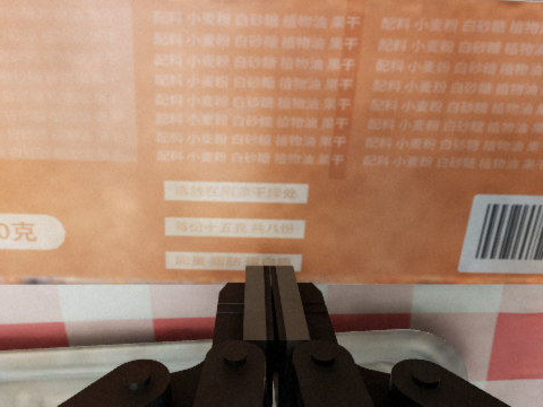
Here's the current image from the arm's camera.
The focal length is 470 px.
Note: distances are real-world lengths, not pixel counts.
1. What's the as-the-crow-flies distance from the spot at <134, 386> to the spot at <26, 390>? Round it. Don't use digits.
Eighteen centimetres
2. What's the depth to the spot at <134, 386>? Round it. Don't use digits.
Eight centimetres
3. From where the camera stands, is the spot at <330, 61> or the spot at <334, 278> closer?
The spot at <330, 61>
4. Can you tell how far the spot at <26, 390> is from the camera? Round it. Don't use digits.
Twenty-two centimetres
5. I want to know how far the spot at <334, 278> is from the spot at <330, 61>. Round it. Don't use digits.
Seven centimetres
